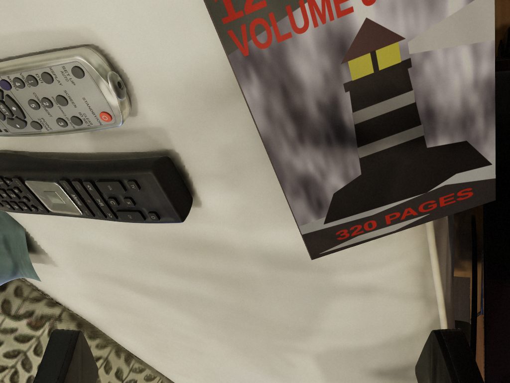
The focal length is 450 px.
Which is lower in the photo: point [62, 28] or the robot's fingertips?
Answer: the robot's fingertips
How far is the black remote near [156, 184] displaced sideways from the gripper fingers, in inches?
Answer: 2.3 left
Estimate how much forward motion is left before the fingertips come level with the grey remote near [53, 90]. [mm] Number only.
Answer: 144
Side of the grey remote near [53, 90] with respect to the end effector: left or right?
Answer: left
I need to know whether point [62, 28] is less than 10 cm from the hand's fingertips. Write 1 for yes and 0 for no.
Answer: 0
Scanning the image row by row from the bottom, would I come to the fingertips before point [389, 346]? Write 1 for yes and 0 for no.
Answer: 0
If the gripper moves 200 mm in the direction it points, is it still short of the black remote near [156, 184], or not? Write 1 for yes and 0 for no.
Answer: 0
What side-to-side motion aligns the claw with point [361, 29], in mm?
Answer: 40 right
